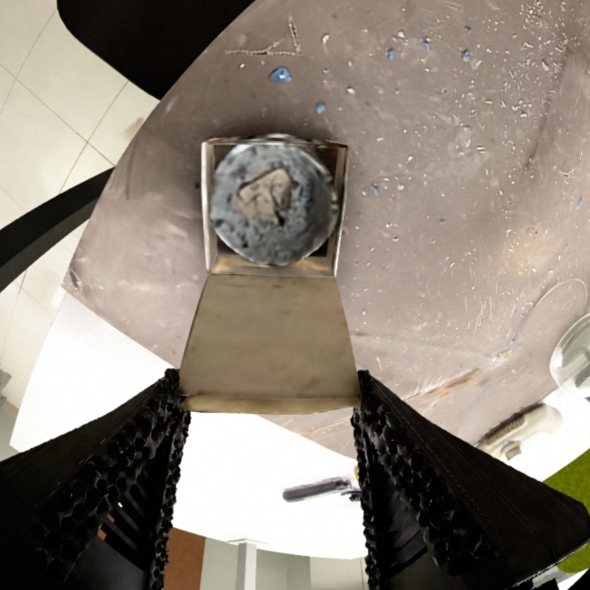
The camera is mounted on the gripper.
What's the depth to the glass alcohol lamp at (584, 363)?
=> Maybe 16.2 cm.
If I drew a straight line from pixel (3, 184) to pixel (259, 44), how long would it be?
=> ~131.1 cm
Compute the depth of pixel (259, 44) in camera coordinates.
=> It's roughly 9.3 cm from the lens.
Please tell me the depth of the grey disc at (251, 195) as seen from the camera.
=> I'd say 12.4 cm.
Compute the depth of pixel (360, 284) in camera coordinates.
=> I'd say 15.4 cm.
Along the viewing direction, how far away is pixel (547, 481)?
=> 80.2 cm from the camera.
